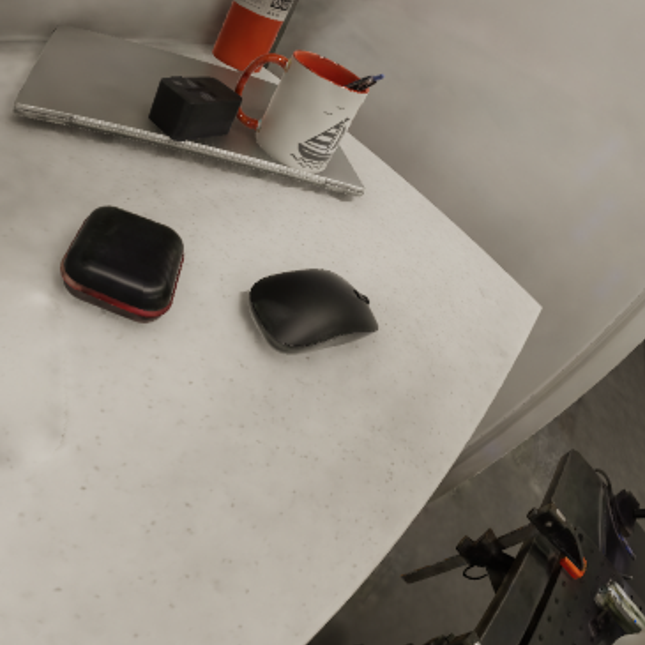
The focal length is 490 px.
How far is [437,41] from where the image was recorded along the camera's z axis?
0.590m

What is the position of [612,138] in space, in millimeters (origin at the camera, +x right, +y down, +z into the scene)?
(382, -211, 518)

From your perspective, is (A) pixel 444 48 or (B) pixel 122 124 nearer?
(B) pixel 122 124

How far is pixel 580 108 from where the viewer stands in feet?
1.726

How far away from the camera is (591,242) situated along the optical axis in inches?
23.06

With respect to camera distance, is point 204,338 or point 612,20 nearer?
point 204,338

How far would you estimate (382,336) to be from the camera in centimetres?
39.0

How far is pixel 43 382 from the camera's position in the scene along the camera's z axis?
22.3 cm

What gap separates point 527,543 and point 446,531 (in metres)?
1.030

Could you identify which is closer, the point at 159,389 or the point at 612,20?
the point at 159,389

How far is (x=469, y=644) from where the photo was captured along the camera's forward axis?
0.317m

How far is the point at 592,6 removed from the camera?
45.8 cm

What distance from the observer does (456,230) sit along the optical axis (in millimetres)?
606

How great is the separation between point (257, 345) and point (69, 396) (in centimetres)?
12.8

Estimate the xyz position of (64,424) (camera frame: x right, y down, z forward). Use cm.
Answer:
(-12.6, 5.6, 21.6)

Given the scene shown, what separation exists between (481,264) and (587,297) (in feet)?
0.606

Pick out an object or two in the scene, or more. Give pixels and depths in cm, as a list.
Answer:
- black computer mouse (311,297): 32.6 cm
- grey laptop (122,82): 41.2 cm
- black box (204,94): 38.3 cm

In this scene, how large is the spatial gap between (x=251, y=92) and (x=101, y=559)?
526 millimetres
